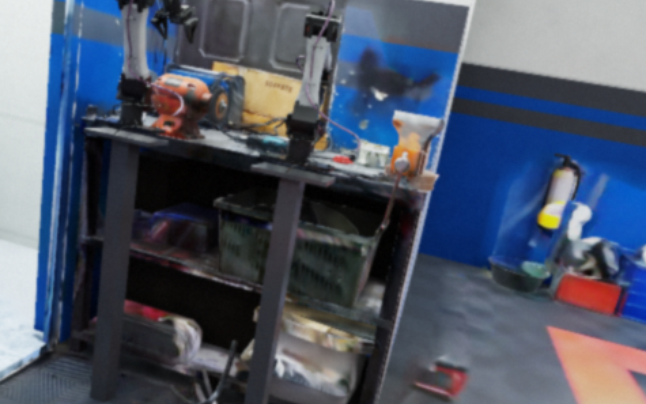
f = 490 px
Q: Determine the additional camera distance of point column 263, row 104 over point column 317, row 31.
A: ~0.73 metres
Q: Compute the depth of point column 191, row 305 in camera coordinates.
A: ~1.88 metres
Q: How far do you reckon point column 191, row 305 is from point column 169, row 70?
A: ~0.96 metres
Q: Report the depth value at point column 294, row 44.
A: ~2.05 metres
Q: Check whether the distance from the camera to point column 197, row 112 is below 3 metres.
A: yes
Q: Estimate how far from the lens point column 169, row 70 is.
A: ~2.03 metres
